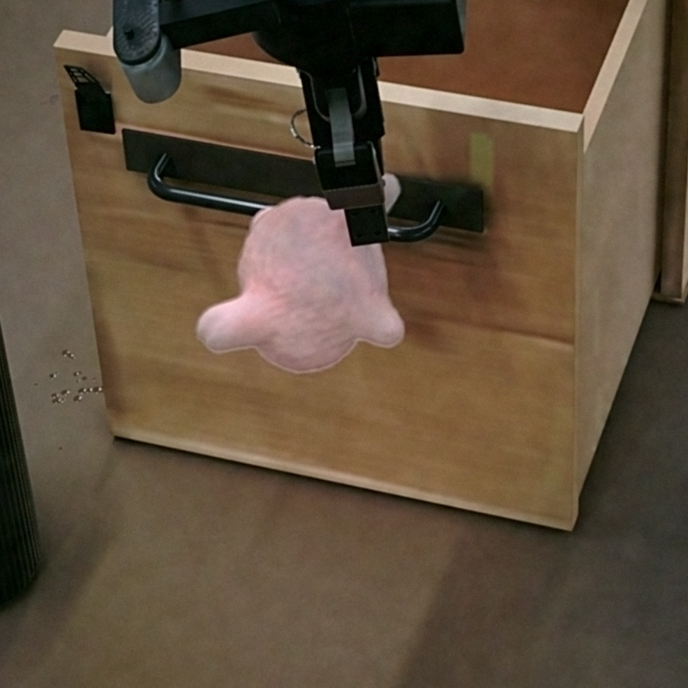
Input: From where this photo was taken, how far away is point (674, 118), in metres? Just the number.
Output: 1.68
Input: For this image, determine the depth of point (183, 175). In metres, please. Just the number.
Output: 1.53
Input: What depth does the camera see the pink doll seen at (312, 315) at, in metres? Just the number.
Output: 1.36
